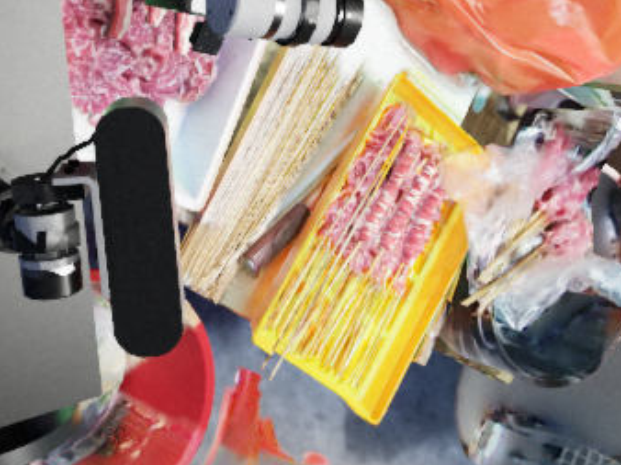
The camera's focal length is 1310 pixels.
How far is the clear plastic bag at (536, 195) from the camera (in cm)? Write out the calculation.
Actual span: about 23.9 cm
Edge pixels: (531, 110), (544, 312)
Span in the image = sqrt((544 - 531)^2 + (312 - 110)^2) = 202 px
Distance = focal length * actual span / span in the image = 1310 * 23.9 / 202 = 155.0 cm
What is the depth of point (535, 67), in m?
1.52
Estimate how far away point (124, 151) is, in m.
0.79
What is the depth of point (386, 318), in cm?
156.2
